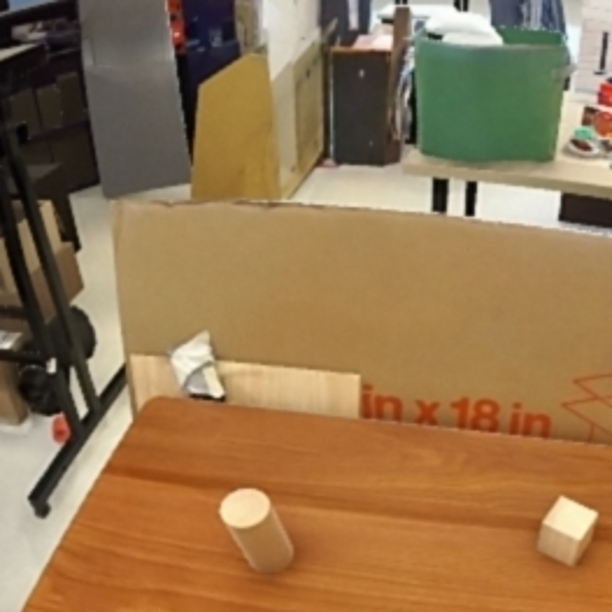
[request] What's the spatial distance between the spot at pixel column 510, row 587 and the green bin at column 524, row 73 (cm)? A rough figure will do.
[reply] Approximately 125 centimeters.
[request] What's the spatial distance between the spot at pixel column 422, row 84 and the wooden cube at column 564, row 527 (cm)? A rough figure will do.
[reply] Approximately 124 centimeters.
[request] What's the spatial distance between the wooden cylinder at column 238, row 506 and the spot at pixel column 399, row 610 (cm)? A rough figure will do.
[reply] Approximately 12 centimeters.
